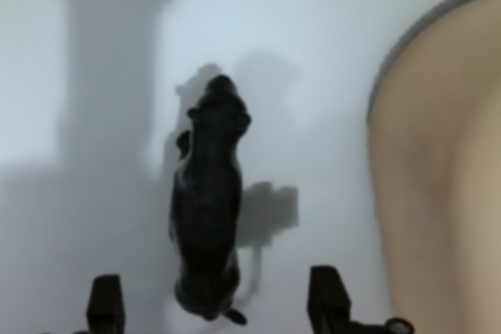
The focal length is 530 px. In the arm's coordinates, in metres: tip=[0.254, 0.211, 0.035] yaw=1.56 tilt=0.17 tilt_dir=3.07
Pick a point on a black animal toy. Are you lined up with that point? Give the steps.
Black animal toy: pixel (209, 213)
Spot straight below the gripper: (212, 272)
Error right in the image ≈ 0.000 m
Error up in the image ≈ 0.019 m
Image right, in the arm's axes = (cos(yaw), sin(yaw)) = (cos(1.56), sin(1.56)) = (0.011, 1.000)
Image up, in the arm's axes = (-sin(yaw), cos(yaw)) = (-1.000, 0.011)
Move = error right × image right + error up × image up = 0.000 × (0.011, 1.000) + 0.019 × (-1.000, 0.011) = (-0.019, 0.000) m
New position = tip + move = (0.254, 0.211) + (-0.019, 0.000) = (0.235, 0.211) m
Length of the move = √((-0.019)² + 0.000²) = 0.019 m
Lined up (within 0.02 m)? 0.019 < 0.02, so yes
